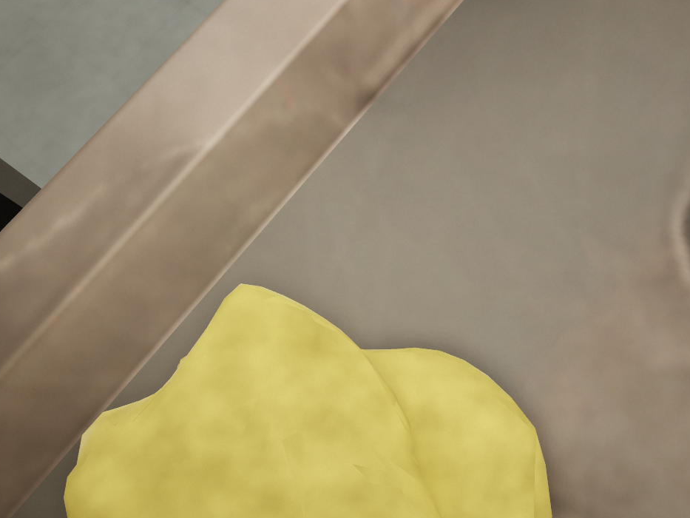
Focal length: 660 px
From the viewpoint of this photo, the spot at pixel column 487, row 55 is 16.9 cm away.
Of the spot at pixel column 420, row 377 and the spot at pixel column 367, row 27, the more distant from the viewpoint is the spot at pixel column 367, row 27.
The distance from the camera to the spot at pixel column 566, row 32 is 16.8 cm.
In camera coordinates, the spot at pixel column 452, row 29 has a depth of 17.3 cm.
